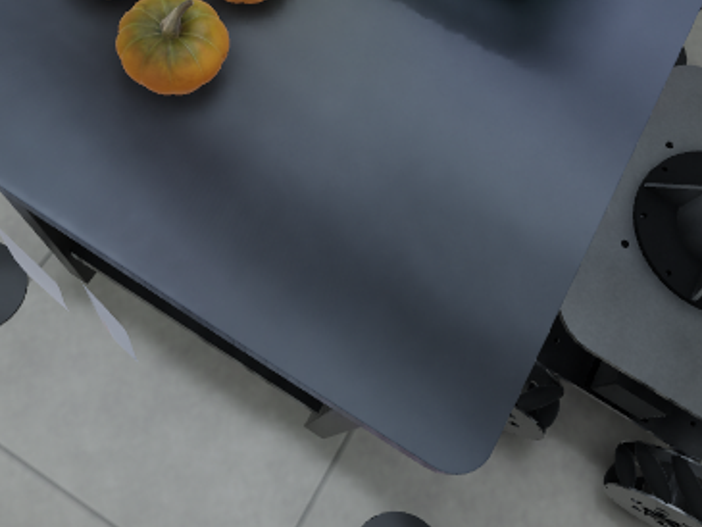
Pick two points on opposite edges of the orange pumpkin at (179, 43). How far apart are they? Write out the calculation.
Real span ≈ 8.1 cm
Endpoints: (115, 43), (228, 43)
Span in the image = 228 - 115 = 113 px
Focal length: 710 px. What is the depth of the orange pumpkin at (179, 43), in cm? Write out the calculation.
Depth = focal length · real span / span in the image = 710 · 8.1 / 113 = 50.9 cm
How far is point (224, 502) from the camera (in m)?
1.121
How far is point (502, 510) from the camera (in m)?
1.153
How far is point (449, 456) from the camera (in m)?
0.467
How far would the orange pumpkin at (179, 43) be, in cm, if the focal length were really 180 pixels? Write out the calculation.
Depth = focal length · real span / span in the image = 180 · 8.1 / 113 = 12.9 cm
